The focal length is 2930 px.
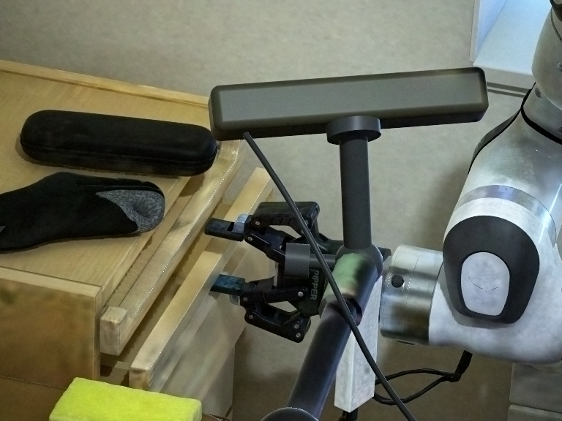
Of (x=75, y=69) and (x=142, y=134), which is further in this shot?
(x=75, y=69)

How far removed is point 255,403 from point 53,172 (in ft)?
1.688

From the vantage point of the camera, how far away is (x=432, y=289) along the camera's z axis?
2.654 meters

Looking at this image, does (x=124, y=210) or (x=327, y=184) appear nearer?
(x=124, y=210)

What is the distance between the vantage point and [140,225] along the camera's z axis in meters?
2.639

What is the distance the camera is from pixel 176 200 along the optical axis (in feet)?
9.157

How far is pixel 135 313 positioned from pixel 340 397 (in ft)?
0.674

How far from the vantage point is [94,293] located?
255.7cm

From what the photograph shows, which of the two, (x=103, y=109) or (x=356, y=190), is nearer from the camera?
(x=356, y=190)

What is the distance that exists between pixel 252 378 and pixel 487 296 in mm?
594

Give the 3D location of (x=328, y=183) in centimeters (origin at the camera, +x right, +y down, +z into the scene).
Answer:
(4.8, -2.7, 301.0)

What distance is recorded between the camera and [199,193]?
9.191 ft

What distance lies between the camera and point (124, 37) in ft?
9.831

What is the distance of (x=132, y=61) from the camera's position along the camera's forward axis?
3.006m

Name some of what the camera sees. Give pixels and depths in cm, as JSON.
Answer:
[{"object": "black glasses case", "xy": [76, 137], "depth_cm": 273.3}]

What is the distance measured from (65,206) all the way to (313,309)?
257 millimetres

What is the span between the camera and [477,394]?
3.078 metres

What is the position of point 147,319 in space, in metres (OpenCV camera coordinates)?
(-0.131, 0.106, 2.874)
